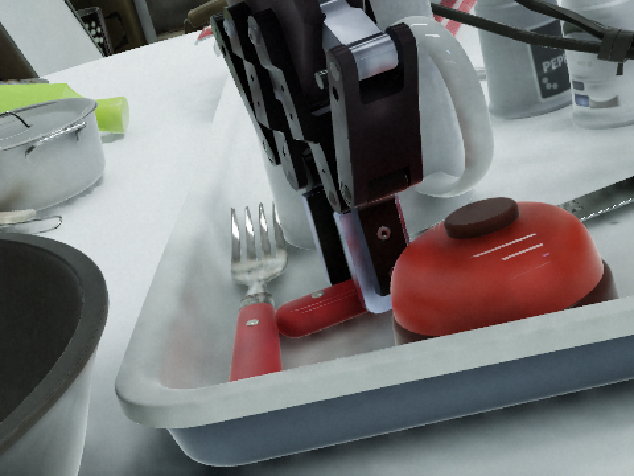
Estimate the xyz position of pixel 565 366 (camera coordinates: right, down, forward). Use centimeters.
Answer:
(7.0, 3.6, 41.3)

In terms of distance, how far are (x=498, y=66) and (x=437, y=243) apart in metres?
0.253

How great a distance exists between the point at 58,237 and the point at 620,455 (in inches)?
15.57

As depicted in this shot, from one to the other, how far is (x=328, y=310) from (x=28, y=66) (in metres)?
1.289

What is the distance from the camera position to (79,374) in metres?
0.383

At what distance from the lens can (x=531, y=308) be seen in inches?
16.64

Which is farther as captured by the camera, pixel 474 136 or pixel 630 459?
pixel 474 136

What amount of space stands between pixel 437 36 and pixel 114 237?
0.745 feet

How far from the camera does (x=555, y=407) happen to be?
419 mm

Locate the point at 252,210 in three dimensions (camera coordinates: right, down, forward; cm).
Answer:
(-2.9, -1.2, 65.3)

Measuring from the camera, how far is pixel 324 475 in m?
0.417

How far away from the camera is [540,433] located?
16.02 inches

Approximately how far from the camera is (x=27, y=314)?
506 mm

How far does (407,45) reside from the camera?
0.424 metres

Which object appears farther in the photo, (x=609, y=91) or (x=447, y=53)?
(x=609, y=91)

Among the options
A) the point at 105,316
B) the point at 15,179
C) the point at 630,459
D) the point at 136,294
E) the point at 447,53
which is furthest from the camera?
the point at 15,179

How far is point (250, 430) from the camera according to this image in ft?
1.383
